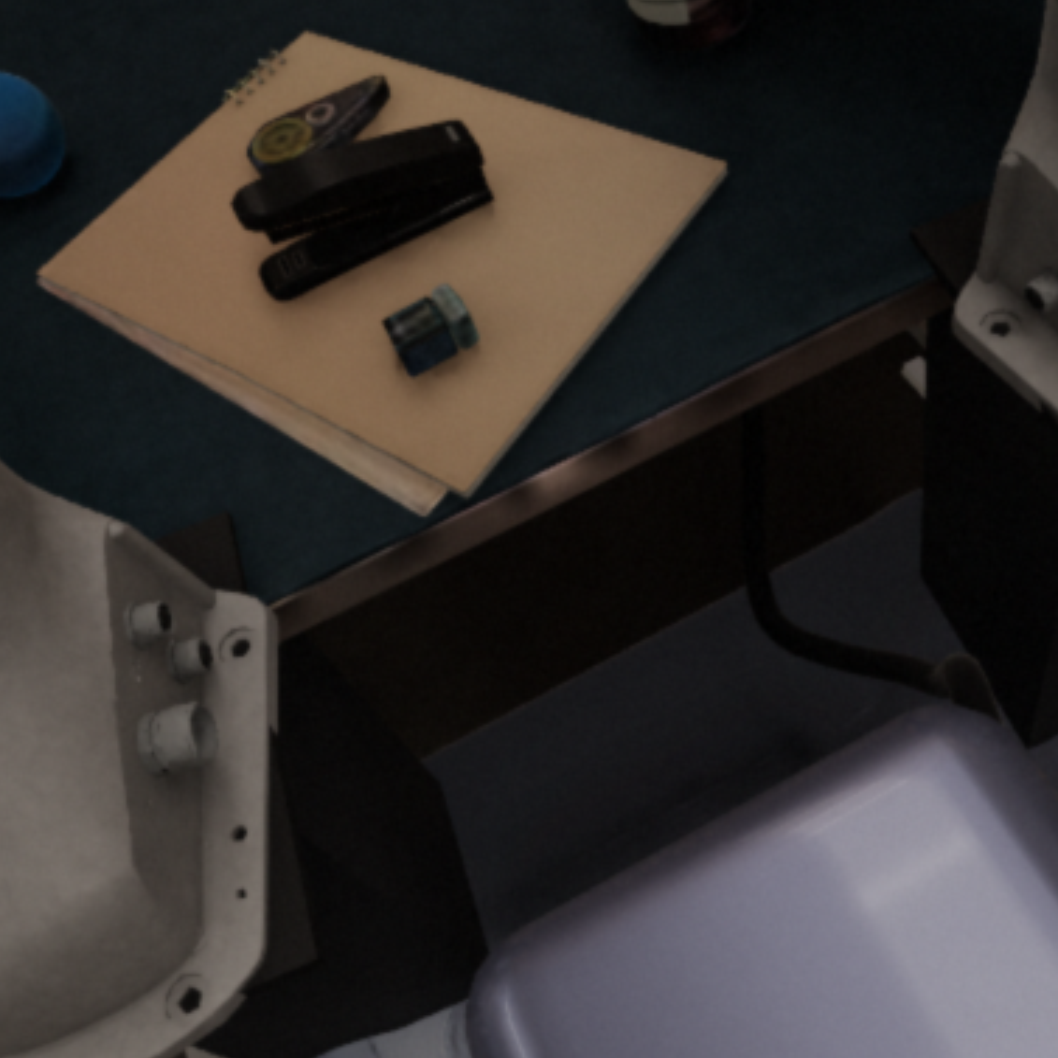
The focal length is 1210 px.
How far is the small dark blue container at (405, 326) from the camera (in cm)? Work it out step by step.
Real span ≈ 2.9 cm
Opposite edges: (405, 309), (435, 364)
Apparent span = √((435 - 405)² + (364 - 309)²) = 63 px
Depth = focal length · real span / apparent span = 1210 · 2.9 / 63 = 55.7 cm
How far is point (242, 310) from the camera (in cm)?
59.9
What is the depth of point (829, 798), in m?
0.39
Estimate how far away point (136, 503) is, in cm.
55.2
